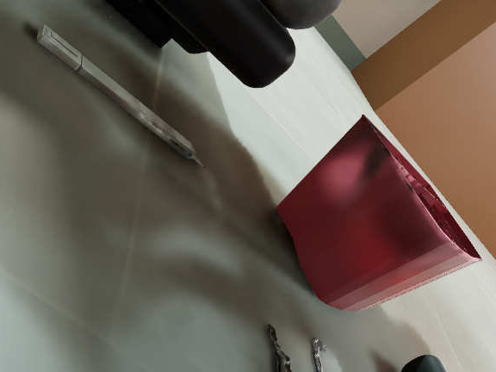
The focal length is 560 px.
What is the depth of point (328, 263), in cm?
52.3
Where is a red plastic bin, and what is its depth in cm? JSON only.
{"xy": [384, 224], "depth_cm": 48.9}
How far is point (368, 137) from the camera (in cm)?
53.2
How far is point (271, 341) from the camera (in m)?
0.397
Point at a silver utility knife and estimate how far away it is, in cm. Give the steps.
Pixel: (121, 99)
Edges: (38, 30), (200, 161)
Size in the image = √((200 - 38)² + (161 - 30)²) = 208 px
Actual size ≈ 16.9 cm
Depth = focal length × actual size / size in the image = 560 × 16.9 / 208 = 45.5 cm
